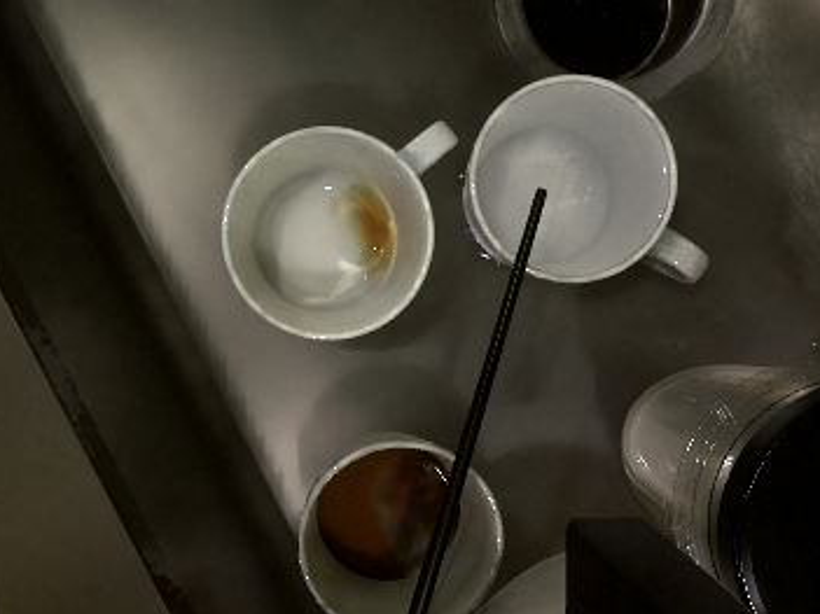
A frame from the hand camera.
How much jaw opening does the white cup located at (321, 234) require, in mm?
Roughly 90 millimetres
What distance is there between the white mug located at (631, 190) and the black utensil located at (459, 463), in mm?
Roughly 138 millimetres
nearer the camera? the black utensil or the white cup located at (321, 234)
The black utensil
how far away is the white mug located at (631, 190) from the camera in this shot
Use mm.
Roughly 406 millimetres
